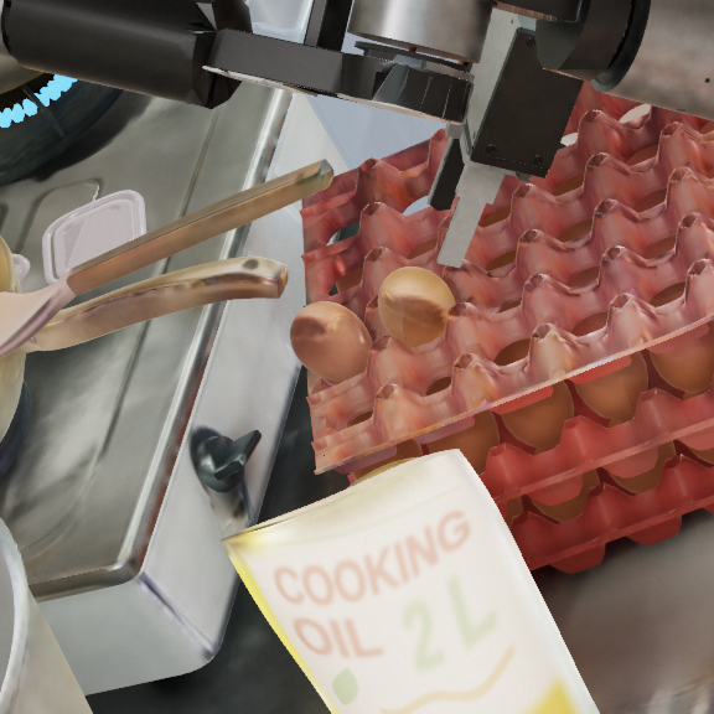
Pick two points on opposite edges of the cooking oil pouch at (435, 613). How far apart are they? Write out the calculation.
Actual span ≈ 12.9 cm
Endpoints: (307, 677), (527, 568)
Apparent span = √((527 - 307)² + (677 - 568)²) = 246 px
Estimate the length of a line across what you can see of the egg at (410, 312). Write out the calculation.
Actual span ≈ 4.3 cm
Endpoints: (400, 340), (427, 270)
Apparent span = √((427 - 400)² + (340 - 270)²) = 75 px
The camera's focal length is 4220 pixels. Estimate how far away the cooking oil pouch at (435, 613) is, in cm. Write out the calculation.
Depth = focal length · actual span / apparent span = 4220 · 12.9 / 246 = 221.3 cm
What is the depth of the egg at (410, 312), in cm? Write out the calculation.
Depth = focal length · actual span / apparent span = 4220 · 4.3 / 75 = 241.9 cm
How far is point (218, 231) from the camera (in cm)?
234.2
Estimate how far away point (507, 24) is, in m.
2.253
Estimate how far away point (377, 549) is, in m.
2.104
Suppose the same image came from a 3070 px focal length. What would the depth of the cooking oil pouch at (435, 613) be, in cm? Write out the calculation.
Depth = focal length · actual span / apparent span = 3070 · 12.9 / 246 = 161.0 cm
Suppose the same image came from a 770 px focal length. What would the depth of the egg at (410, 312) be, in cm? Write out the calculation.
Depth = focal length · actual span / apparent span = 770 · 4.3 / 75 = 44.1 cm
